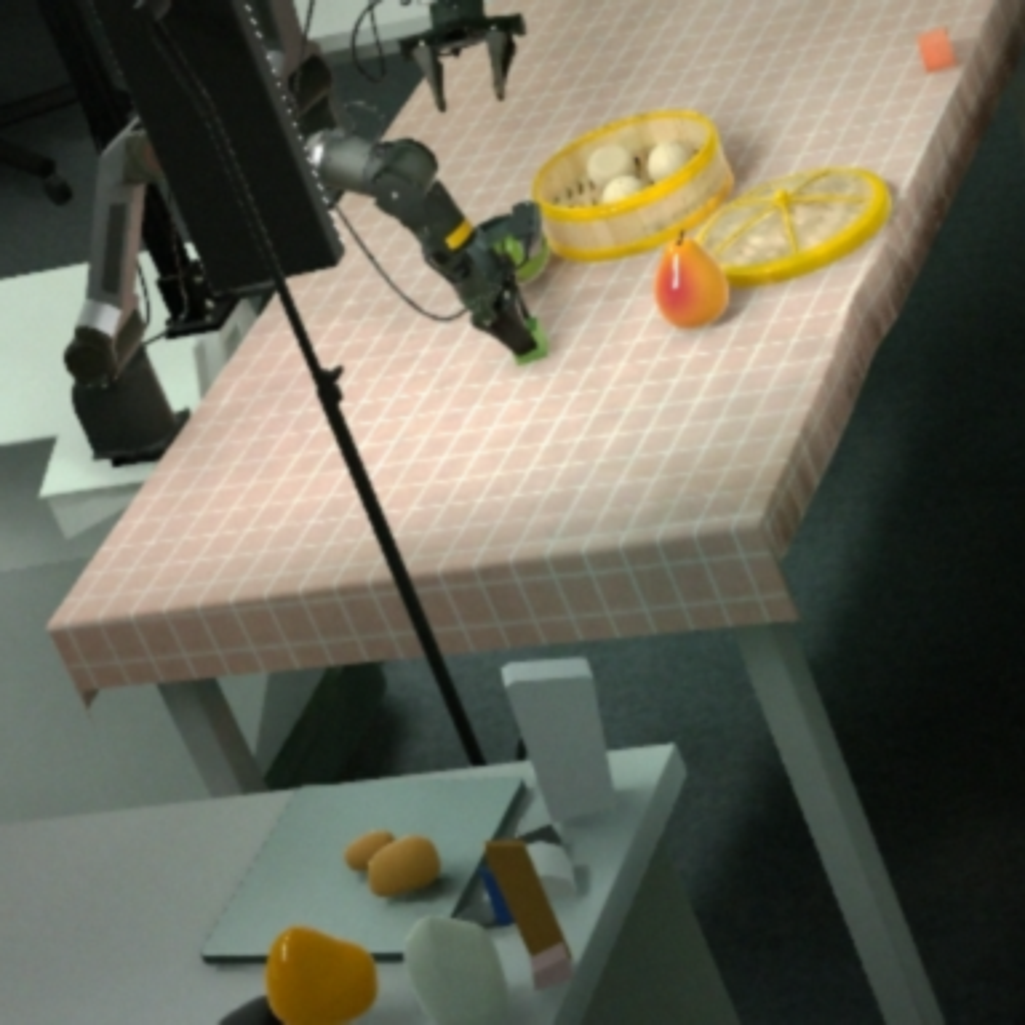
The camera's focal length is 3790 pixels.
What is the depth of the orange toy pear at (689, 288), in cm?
398.4
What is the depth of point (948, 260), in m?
5.628
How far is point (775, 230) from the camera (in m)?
4.042
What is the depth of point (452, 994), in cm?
303.7
